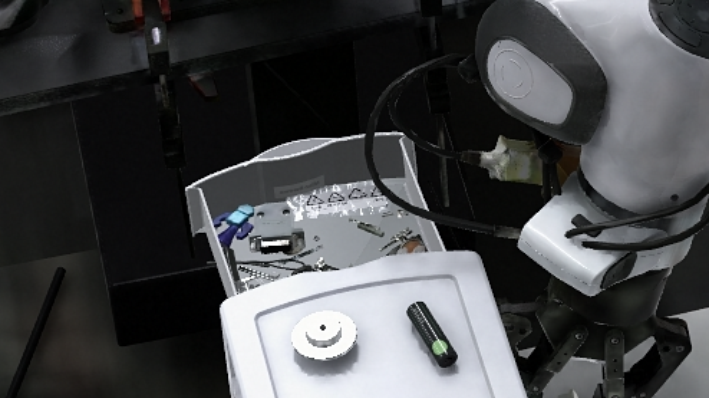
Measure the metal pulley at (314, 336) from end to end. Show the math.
Real size ≈ 4.4 cm
Endpoints: (291, 336), (357, 336)
Size in the image = 357 - 291 = 66 px
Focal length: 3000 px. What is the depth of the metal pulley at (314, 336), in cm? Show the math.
Distance from the camera = focal length * real size / size in the image = 3000 * 4.4 / 66 = 200.0 cm
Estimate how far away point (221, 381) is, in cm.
321.1
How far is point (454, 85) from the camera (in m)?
3.466
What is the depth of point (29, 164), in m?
3.441
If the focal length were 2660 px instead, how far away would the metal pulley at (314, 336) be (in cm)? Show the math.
Distance from the camera = focal length * real size / size in the image = 2660 * 4.4 / 66 = 177.3 cm
